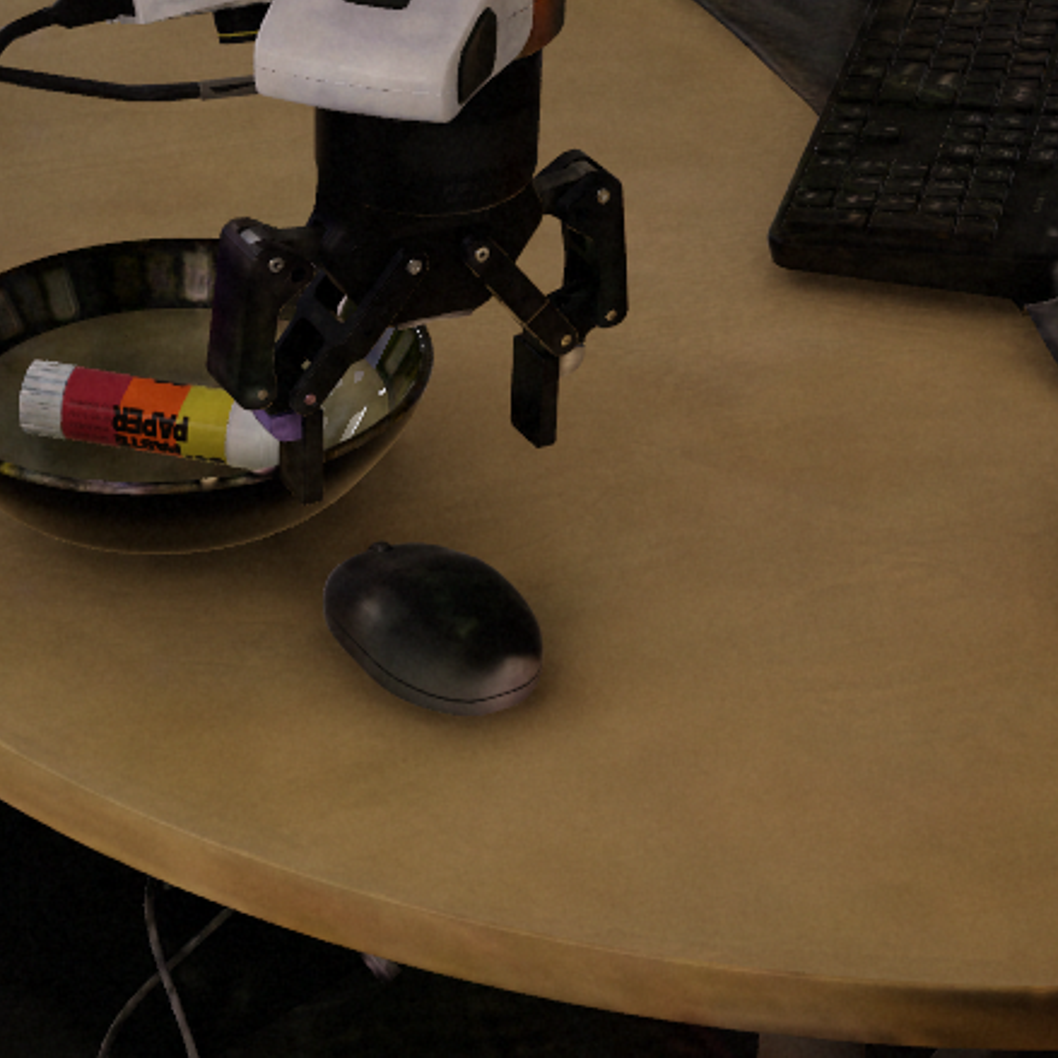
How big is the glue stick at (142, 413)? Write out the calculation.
Actual span ≈ 8.2 cm
Edges: (22, 394), (225, 427)
Apparent span = sqrt((225 - 22)^2 + (427 - 394)^2) = 206 px
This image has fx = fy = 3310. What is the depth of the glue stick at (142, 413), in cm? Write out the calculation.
Distance = focal length * actual span / apparent span = 3310 * 8.2 / 206 = 131.8 cm
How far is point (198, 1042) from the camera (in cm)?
207.4
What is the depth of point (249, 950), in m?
2.080
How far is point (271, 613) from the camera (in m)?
1.218
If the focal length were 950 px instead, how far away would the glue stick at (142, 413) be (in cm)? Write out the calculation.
Distance = focal length * actual span / apparent span = 950 * 8.2 / 206 = 37.8 cm
